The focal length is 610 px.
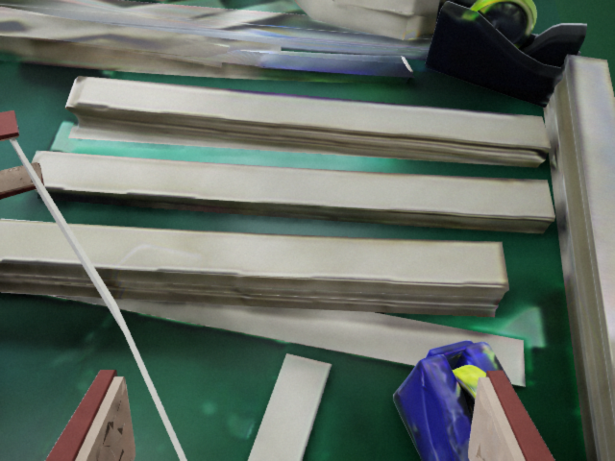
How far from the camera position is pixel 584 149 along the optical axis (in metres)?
0.698

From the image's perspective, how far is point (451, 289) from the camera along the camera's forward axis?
2.017 feet

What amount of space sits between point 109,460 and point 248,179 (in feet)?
1.949

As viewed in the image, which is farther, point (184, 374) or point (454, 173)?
point (454, 173)

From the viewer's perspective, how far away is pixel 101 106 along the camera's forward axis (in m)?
0.756

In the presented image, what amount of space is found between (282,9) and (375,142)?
32.3 centimetres

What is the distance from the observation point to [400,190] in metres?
0.705

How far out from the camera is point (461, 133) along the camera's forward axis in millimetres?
761

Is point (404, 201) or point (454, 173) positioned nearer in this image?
point (404, 201)

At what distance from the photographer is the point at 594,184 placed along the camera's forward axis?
0.668 m

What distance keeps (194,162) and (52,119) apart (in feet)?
0.735

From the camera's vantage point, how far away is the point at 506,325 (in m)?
0.658

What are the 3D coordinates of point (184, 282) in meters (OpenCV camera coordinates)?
(-0.123, 0.053, 0.607)

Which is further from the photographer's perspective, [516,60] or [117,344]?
[516,60]

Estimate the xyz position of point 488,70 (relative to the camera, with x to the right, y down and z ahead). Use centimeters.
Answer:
(25.3, -22.4, 84.6)

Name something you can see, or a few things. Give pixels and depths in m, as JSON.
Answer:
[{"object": "long cardboard strip", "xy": [111, 305], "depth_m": 0.362}, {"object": "black tape dispenser", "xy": [510, 57], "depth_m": 0.817}]

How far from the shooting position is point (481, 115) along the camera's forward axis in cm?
78.1

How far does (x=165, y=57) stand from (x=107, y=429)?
2.542 feet
